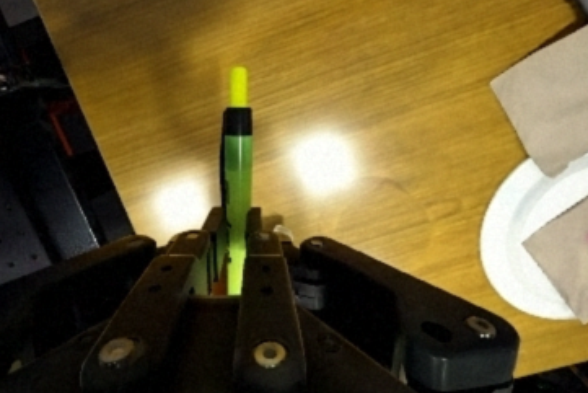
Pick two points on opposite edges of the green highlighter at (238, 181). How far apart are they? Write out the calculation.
True size ≈ 1.6 cm
Endpoints: (220, 181), (252, 181)
Size in the image = 252 - 220 = 32 px
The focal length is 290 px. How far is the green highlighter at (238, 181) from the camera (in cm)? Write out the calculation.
Distance from the camera = focal length * true size / size in the image = 290 * 1.6 / 32 = 14.5 cm
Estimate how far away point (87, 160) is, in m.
0.429
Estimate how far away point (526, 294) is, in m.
0.284
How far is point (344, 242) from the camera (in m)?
0.282
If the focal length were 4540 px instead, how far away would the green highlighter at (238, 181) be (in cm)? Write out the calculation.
Distance from the camera = focal length * true size / size in the image = 4540 * 1.6 / 32 = 227.0 cm
